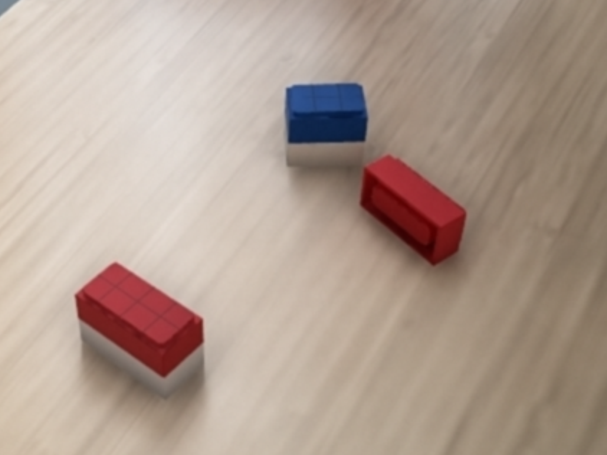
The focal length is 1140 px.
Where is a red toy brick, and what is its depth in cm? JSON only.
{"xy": [400, 199], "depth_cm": 33.1}
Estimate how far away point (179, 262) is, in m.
0.333
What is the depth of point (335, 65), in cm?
39.4
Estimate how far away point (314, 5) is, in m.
0.419
